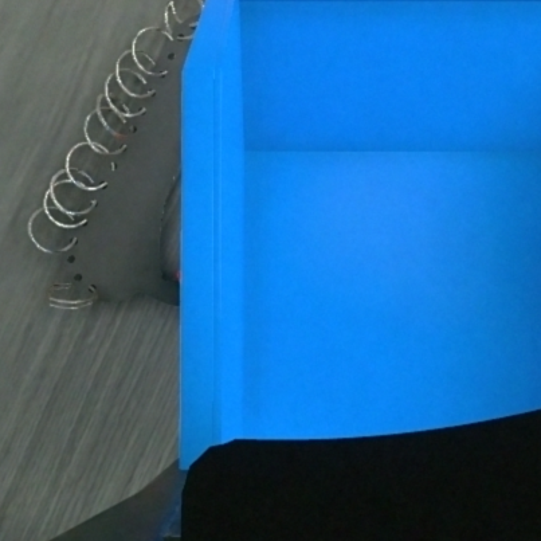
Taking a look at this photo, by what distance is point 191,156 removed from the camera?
0.095 m

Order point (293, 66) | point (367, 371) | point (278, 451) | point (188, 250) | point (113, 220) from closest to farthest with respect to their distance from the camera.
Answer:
point (278, 451)
point (188, 250)
point (293, 66)
point (367, 371)
point (113, 220)

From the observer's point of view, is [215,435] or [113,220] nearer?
[215,435]

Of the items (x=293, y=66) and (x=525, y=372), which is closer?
(x=293, y=66)

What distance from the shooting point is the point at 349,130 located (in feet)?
0.565

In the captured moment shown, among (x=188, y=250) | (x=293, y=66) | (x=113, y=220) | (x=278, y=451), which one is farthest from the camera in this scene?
(x=113, y=220)

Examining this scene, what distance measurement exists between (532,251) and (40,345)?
233mm

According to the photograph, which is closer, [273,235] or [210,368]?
[210,368]

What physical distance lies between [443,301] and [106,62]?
21.7 cm

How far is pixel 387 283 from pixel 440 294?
1.5 cm

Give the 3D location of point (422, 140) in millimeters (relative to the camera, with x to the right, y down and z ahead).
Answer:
(41, -35, 175)

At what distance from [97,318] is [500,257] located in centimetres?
20.4

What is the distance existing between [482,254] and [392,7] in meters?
0.070

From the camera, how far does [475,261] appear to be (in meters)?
0.178

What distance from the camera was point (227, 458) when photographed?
1.8cm

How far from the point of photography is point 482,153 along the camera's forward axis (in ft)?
0.582

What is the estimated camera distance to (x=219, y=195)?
95mm

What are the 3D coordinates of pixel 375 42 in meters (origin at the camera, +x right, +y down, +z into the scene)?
(0.025, -0.054, 0.154)

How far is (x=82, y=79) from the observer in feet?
1.036

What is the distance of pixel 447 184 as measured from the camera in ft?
0.582

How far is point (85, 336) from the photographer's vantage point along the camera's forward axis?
0.319 metres

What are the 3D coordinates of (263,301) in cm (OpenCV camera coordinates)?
(-0.2, 0.8, 17.8)

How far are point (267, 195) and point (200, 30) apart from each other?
71 mm
